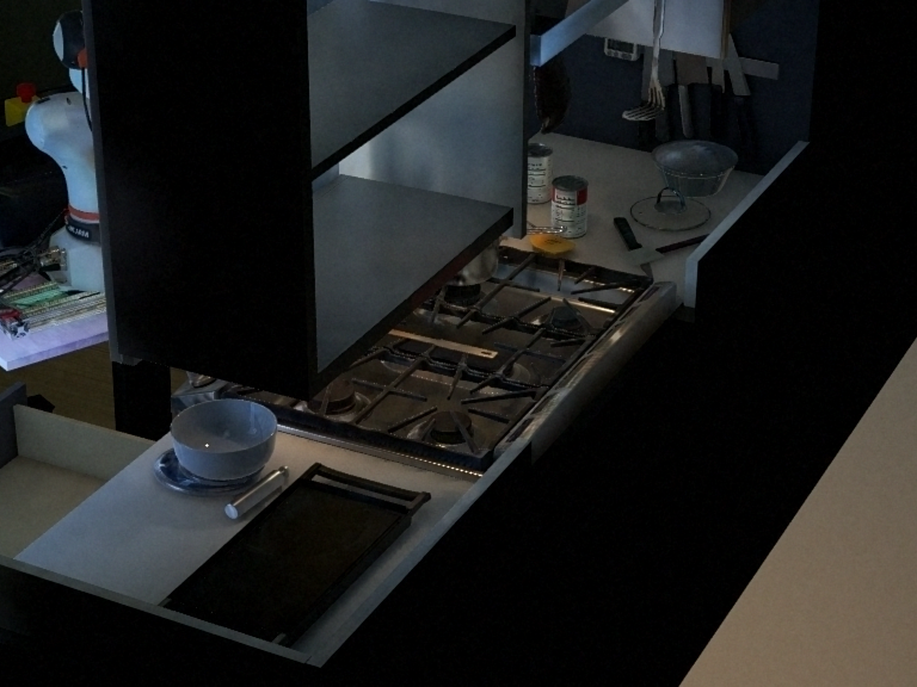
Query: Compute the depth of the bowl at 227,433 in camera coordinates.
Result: It's about 12.3 ft away.
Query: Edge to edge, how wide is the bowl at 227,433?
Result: It's about 0.6 ft across.
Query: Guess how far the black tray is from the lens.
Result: Roughly 11.2 ft from the viewpoint.
